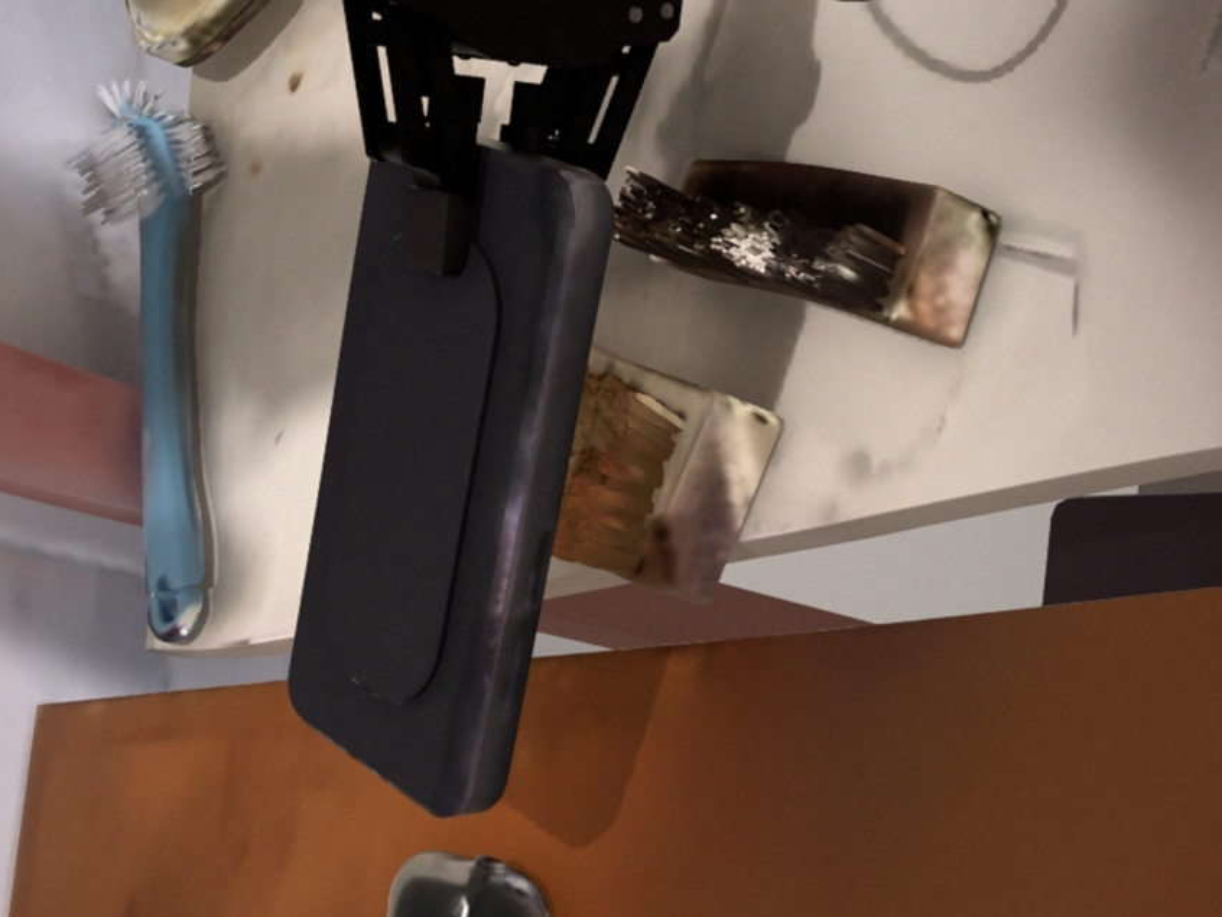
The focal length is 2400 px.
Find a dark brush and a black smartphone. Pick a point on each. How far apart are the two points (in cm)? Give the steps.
Dark brush: pixel (783, 231), depth ~ 60.8 cm
Black smartphone: pixel (423, 692), depth ~ 59.9 cm
Gap in the image plane ~ 14.7 cm
Depth gap = 60.8 - 59.9 = 0.9 cm
Total distance = sqrt(gap in the image plane**2 + depth gap**2) = sqrt(14.7**2 + 0.9**2) = 14.7 cm
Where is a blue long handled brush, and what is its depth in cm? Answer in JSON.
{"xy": [159, 156], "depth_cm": 91.4}
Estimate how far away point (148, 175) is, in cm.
91.1
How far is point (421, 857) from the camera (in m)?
0.679
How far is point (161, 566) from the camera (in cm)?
85.6
